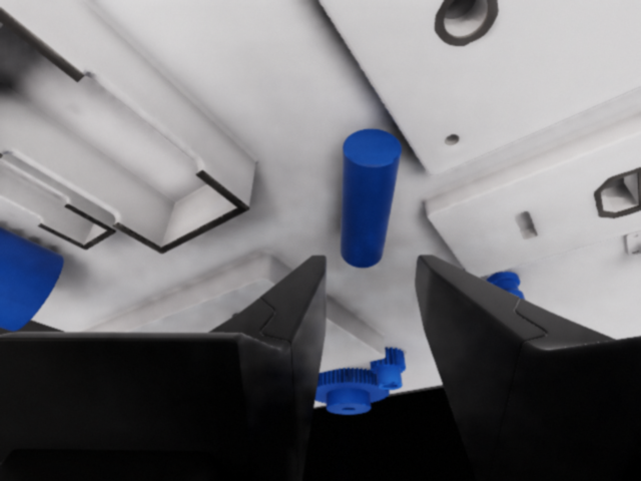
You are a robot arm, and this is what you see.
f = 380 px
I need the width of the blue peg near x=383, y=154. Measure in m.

roughly 0.015 meters

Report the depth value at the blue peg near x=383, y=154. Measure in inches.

roughly 4.1 inches

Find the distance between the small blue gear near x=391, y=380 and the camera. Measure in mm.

roughly 233 millimeters

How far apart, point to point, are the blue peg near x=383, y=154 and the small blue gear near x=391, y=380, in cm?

roughly 17.0 centimeters

